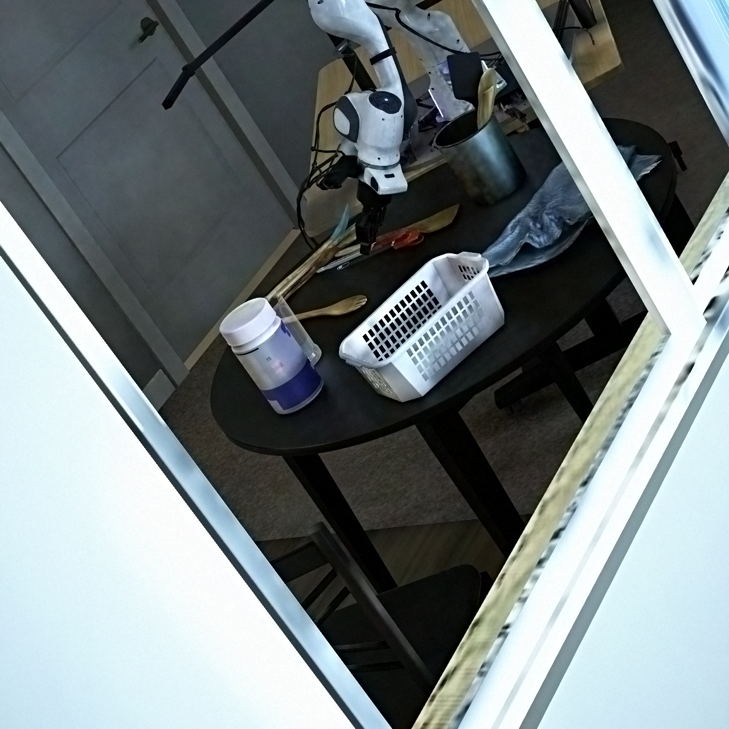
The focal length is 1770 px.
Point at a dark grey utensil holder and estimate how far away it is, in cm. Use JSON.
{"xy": [482, 163], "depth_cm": 362.5}
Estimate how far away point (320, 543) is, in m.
2.696
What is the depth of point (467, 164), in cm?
363.1
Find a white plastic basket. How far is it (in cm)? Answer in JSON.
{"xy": [450, 342], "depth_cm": 326.2}
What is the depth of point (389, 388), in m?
3.166
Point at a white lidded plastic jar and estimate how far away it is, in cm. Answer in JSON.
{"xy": [247, 338], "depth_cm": 330.5}
